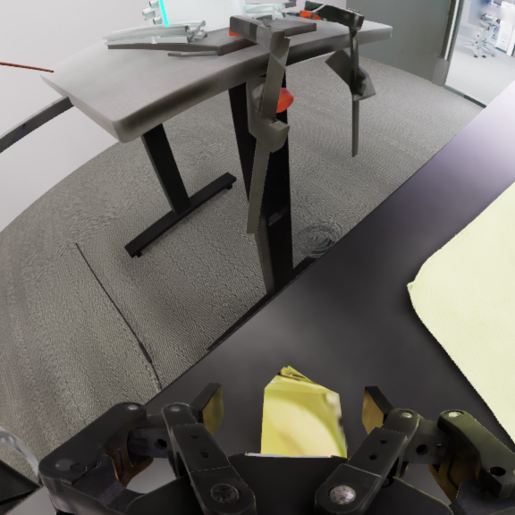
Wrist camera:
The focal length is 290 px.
Question: Exercise: find the lateral displacement from the fingertips to the point at (265, 373). Answer in cm. Positive means right.
Answer: -2

Question: If I wanted my jaws lined up with the point at (492, 388), how far would I slide sideways in cm? Use signs: + is right.
Answer: 16

Question: Determine the axial distance between the fingertips and the point at (265, 373). Answer in cm.
Answer: 5

Question: Based on the wrist camera, what up or down move of the end effector aligns it with the point at (492, 388) in cm? Use signs: + is down.
Answer: 3

Question: How far forward must the end effector still travel before its fingertips draw even with the point at (492, 388) in cm?
Answer: 3

